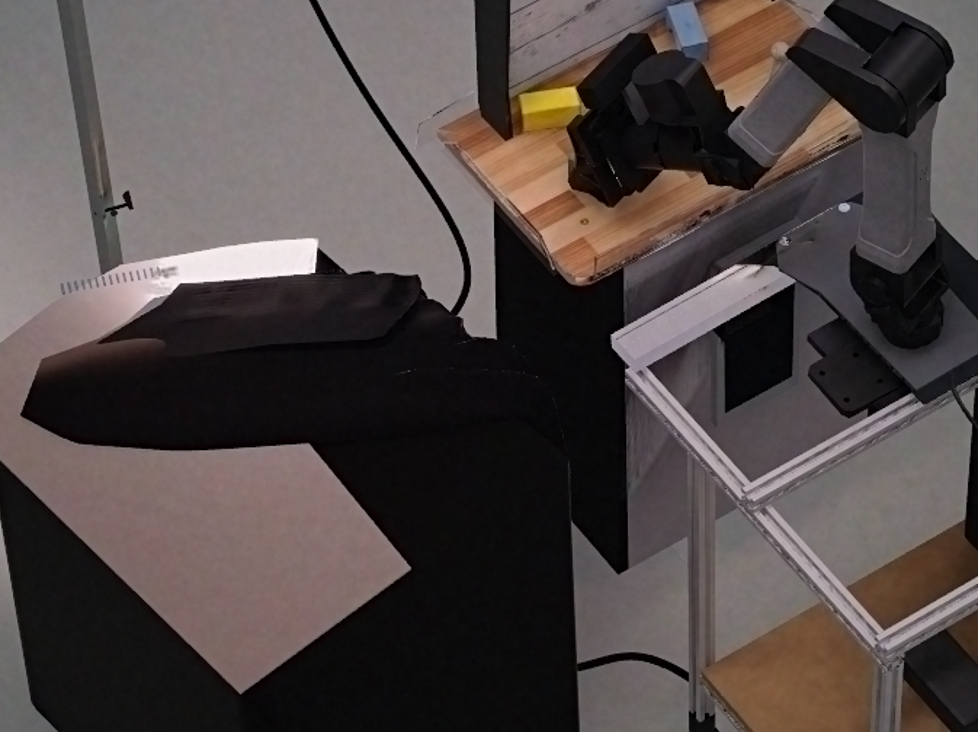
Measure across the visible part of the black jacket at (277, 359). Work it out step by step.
Actual span ≈ 47.8 cm
Edges: (48, 355), (528, 364)
Span in pixels = √((528 - 48)² + (364 - 355)²) = 480 px
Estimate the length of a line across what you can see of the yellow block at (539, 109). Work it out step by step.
Actual span ≈ 6.2 cm
Edges: (518, 113), (579, 104)
Span in pixels = √((579 - 518)² + (113 - 104)²) = 62 px
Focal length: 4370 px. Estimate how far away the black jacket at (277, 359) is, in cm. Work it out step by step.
Distance from the camera = focal length × actual span / span in pixels = 4370 × 47.8 / 480 = 435.2 cm
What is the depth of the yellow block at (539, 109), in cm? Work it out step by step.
Distance from the camera = focal length × actual span / span in pixels = 4370 × 6.2 / 62 = 437.0 cm
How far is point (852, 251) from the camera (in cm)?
415.5
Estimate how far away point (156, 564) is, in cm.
418.8
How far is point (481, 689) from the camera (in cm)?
439.7
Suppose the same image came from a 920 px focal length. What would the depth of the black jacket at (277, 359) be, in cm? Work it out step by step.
Distance from the camera = focal length × actual span / span in pixels = 920 × 47.8 / 480 = 91.6 cm
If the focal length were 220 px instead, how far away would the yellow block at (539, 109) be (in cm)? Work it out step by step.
Distance from the camera = focal length × actual span / span in pixels = 220 × 6.2 / 62 = 22.0 cm
